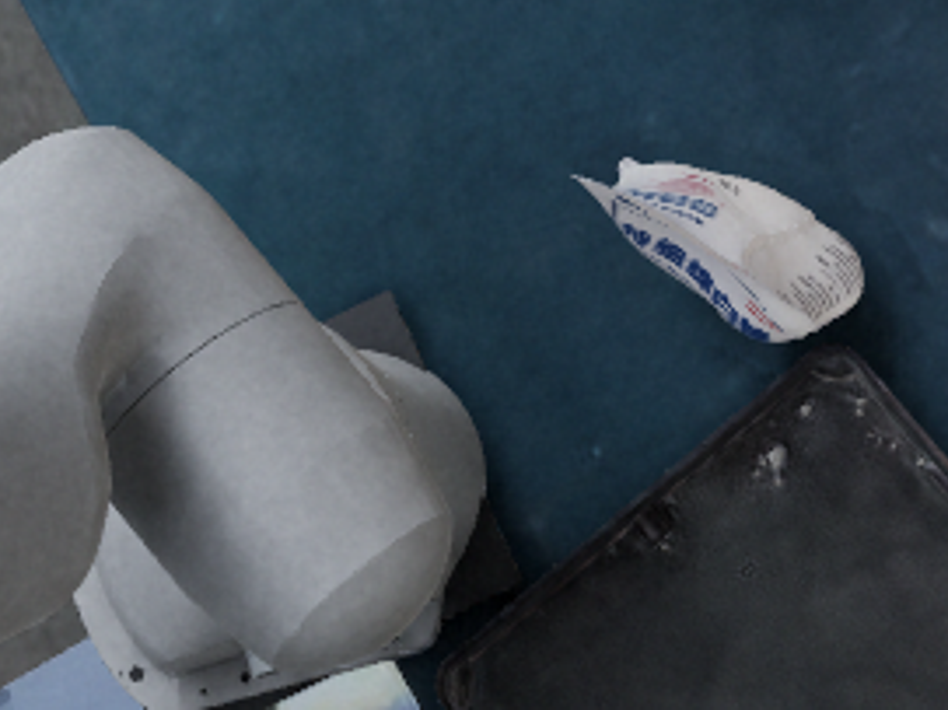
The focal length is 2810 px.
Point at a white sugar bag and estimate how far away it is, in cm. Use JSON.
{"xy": [778, 271], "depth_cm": 139.1}
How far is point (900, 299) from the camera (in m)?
1.501
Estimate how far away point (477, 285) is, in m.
1.513
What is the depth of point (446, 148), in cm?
153.5
